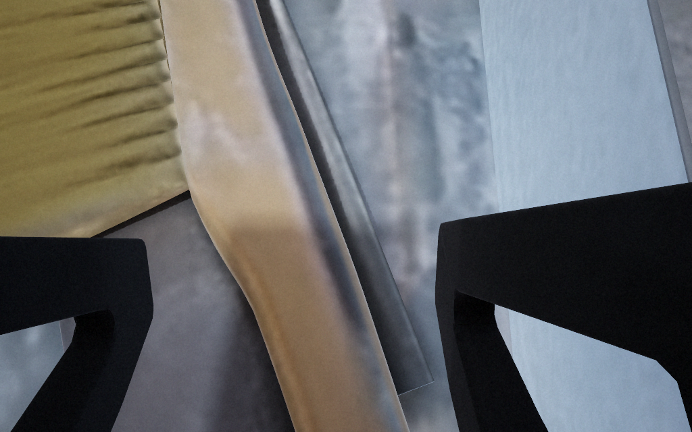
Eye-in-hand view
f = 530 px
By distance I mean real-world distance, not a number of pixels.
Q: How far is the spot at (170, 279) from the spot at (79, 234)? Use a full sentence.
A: The spot at (170, 279) and the spot at (79, 234) are 2.8 cm apart.
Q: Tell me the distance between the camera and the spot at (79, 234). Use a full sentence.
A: In camera coordinates, the spot at (79, 234) has a depth of 15.1 cm.
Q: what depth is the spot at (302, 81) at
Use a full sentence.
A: The spot at (302, 81) sits 18.2 cm from the camera.
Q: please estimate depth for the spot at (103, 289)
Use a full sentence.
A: The spot at (103, 289) sits 7.3 cm from the camera.
